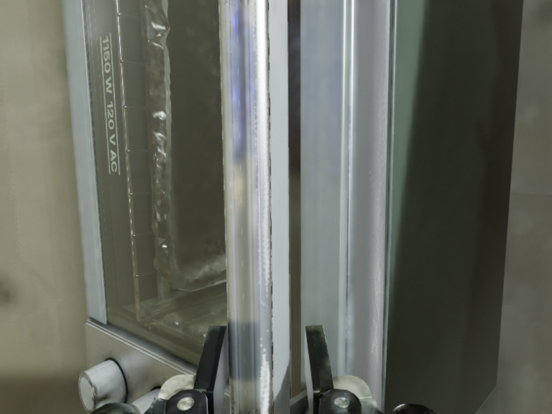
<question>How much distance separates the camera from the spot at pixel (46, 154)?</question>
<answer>about 342 mm</answer>
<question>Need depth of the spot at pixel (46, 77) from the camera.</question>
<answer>about 337 mm</answer>
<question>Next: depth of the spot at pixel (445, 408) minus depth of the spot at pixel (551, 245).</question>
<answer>about -276 mm</answer>
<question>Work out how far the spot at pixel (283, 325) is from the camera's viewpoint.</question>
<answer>about 151 mm</answer>
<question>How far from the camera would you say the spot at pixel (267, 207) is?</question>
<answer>about 139 mm</answer>
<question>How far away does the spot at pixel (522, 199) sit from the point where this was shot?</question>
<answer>about 652 mm</answer>
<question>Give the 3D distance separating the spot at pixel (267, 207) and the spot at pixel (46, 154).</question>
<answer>about 282 mm</answer>
